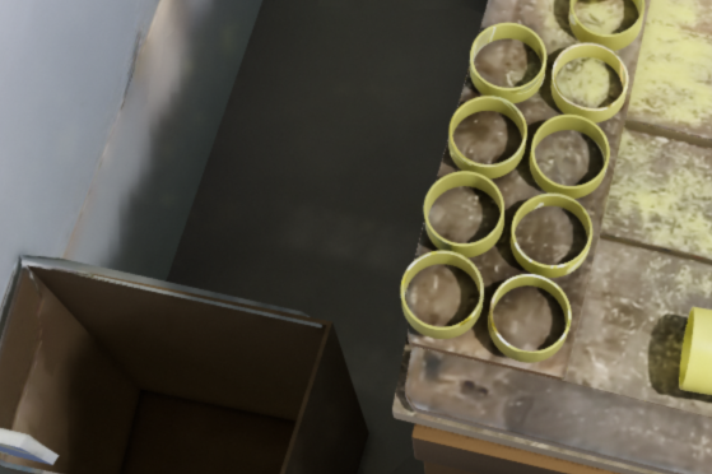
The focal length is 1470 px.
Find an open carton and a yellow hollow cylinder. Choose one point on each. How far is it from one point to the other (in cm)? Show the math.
Open carton: pixel (199, 466), depth: about 176.3 cm
Yellow hollow cylinder: pixel (697, 351), depth: about 88.6 cm
Gap in the image plane: about 58.4 cm
Depth gap = 176.3 - 88.6 = 87.7 cm
Straight-line distance = sqrt(gap in the image plane^2 + depth gap^2) = sqrt(58.4^2 + 87.7^2) = 105.4 cm
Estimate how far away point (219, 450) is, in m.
1.773
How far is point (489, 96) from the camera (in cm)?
97.3
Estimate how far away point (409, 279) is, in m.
0.932
